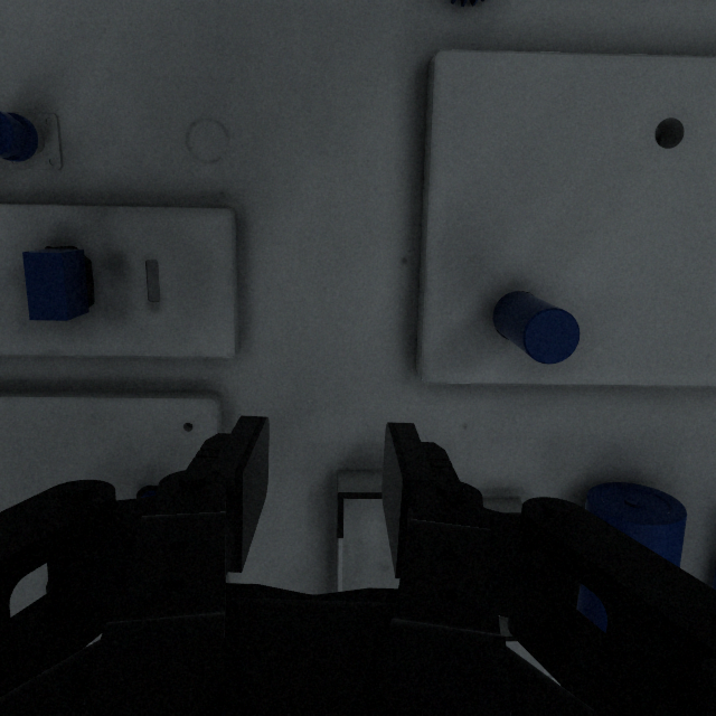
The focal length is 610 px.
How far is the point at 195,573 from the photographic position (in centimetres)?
7.6

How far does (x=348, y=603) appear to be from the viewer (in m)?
0.081

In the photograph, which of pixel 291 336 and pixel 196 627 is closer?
pixel 196 627

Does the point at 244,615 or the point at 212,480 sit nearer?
the point at 244,615

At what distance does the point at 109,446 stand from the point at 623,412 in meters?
0.190

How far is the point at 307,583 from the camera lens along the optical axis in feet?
0.796

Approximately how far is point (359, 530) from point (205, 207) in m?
0.131

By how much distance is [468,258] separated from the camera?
20.0 cm

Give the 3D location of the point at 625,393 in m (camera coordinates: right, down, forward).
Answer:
(0.100, 0.013, 0.227)

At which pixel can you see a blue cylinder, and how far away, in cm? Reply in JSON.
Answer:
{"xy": [545, 327], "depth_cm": 16.9}

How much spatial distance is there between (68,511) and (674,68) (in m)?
0.204

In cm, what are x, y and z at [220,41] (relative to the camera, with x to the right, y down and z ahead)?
(-4.4, -10.2, 19.5)

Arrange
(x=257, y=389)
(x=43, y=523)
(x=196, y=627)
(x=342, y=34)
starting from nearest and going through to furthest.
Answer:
(x=196, y=627) < (x=43, y=523) < (x=342, y=34) < (x=257, y=389)

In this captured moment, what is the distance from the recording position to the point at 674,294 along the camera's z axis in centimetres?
20.4

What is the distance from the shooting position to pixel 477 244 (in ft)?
0.652

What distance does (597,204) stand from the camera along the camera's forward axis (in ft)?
0.645

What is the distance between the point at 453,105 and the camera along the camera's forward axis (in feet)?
0.619

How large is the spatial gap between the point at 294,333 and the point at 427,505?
121 millimetres
